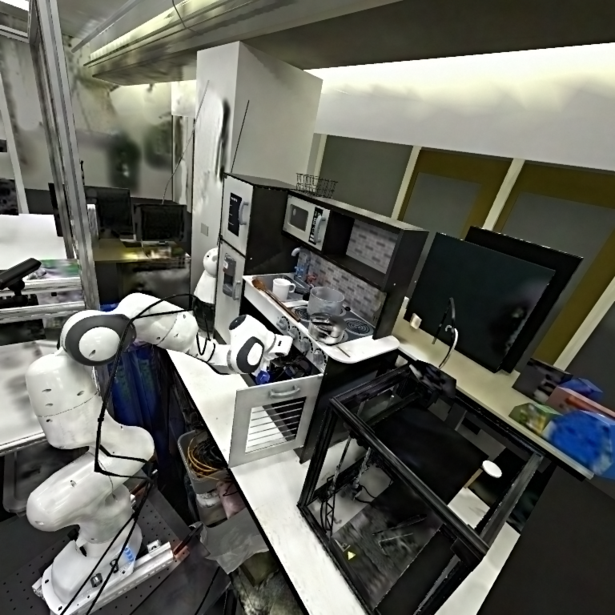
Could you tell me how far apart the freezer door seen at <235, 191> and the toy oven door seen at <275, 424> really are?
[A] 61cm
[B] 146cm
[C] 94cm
[C]

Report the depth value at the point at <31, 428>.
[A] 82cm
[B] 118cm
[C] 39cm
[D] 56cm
[B]

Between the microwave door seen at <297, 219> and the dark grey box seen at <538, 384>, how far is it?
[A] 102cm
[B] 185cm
[A]

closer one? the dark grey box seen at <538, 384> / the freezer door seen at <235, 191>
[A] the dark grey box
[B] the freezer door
[A]

